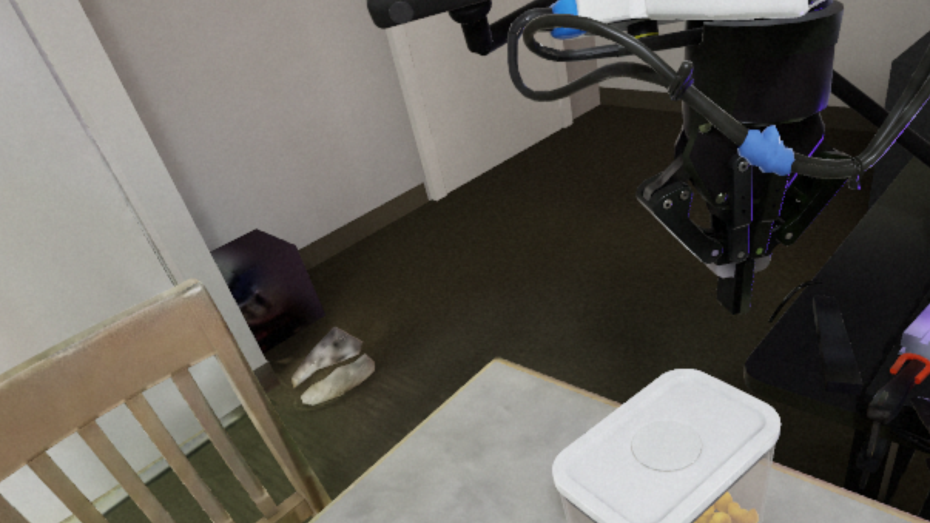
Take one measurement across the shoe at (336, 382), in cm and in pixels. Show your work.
Real size ≈ 24.8 cm
Edges: (305, 402), (372, 360)
Apparent size = √((372 − 305)² + (402 − 360)²) = 79 px
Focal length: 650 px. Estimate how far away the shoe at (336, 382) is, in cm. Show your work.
Distance from the camera = focal length × real size ÷ apparent size = 650 × 24.8 ÷ 79 = 204.1 cm
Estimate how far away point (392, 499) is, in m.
0.698
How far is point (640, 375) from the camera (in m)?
1.930
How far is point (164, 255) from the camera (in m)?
1.814
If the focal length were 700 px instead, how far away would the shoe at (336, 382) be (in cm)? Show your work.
Distance from the camera = focal length × real size ÷ apparent size = 700 × 24.8 ÷ 79 = 219.7 cm
